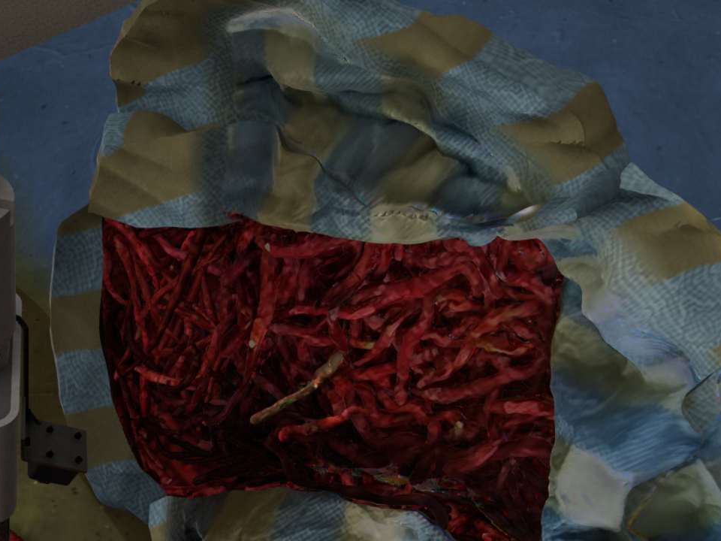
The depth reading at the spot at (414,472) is 0.750 meters.
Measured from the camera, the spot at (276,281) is 0.816 meters away.
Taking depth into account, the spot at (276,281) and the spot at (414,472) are 0.194 meters apart.
